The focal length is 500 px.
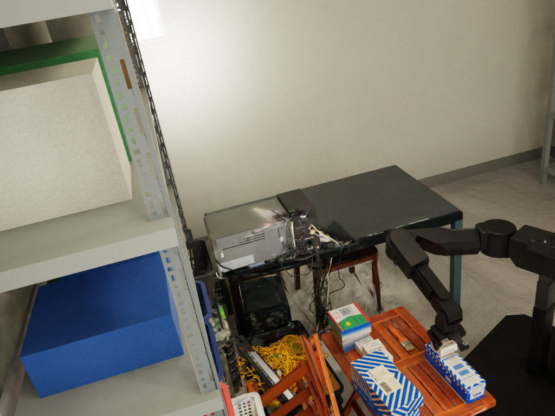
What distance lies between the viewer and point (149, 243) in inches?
32.70

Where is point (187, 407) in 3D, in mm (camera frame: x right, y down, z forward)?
(-181, 400, 1002)

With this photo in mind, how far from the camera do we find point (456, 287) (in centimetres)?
265.2

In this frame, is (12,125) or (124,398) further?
(124,398)

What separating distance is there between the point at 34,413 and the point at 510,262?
9.670 feet

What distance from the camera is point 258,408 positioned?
155.5cm

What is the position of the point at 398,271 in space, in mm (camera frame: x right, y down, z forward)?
(800, 417, 3293)

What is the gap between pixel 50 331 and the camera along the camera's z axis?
3.574 ft

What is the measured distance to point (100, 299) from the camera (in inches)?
45.97

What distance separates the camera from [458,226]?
2480 mm

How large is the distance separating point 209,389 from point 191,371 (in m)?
0.08

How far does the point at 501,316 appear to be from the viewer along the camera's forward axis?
109.82 inches

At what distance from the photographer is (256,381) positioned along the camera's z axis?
6.819 ft

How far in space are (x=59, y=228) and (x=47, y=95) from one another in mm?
232

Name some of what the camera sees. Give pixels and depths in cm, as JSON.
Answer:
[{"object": "big blue striped box", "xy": [379, 374], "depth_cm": 172.9}, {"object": "folded wooden chair", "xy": [314, 357], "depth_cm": 176.2}, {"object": "drain box", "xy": [348, 327], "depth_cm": 198.7}]

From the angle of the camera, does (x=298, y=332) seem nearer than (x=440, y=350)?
No

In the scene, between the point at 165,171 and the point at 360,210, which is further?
the point at 360,210

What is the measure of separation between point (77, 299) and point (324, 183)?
195.3cm
